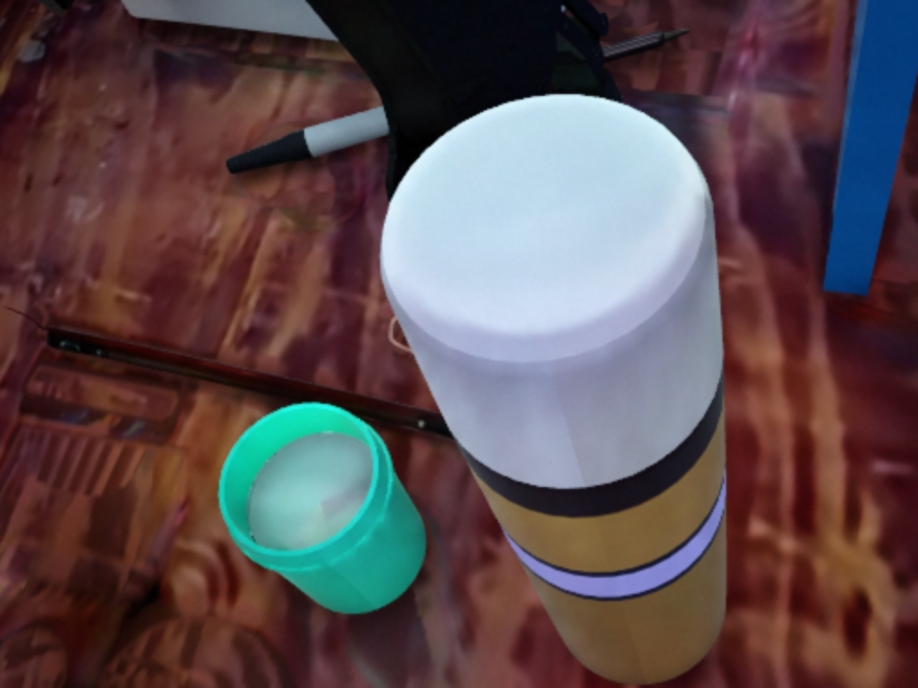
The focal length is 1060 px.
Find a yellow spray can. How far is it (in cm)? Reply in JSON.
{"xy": [629, 583], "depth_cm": 28.3}
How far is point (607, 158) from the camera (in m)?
0.196
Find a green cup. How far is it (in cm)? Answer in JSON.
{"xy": [290, 475], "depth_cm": 39.9}
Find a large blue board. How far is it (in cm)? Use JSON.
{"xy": [859, 187], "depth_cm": 38.2}
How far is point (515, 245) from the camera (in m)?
0.192
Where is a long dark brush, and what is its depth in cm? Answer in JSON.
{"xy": [134, 353], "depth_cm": 49.1}
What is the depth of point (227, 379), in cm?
47.7
